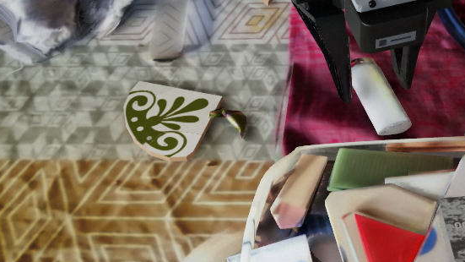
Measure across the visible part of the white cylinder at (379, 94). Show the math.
Real size: about 2.5 cm
Opposite edges: (362, 104), (391, 88)
Size in the image = sqrt((391 - 362)^2 + (104 - 88)^2) = 33 px
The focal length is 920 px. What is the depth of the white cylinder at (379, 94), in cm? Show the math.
Depth = focal length * real size / size in the image = 920 * 2.5 / 33 = 69.7 cm
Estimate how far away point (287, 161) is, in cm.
57.5
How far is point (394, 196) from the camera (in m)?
0.533
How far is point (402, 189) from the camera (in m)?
0.536
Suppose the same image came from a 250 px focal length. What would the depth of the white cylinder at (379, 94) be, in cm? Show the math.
Depth = focal length * real size / size in the image = 250 * 2.5 / 33 = 18.9 cm
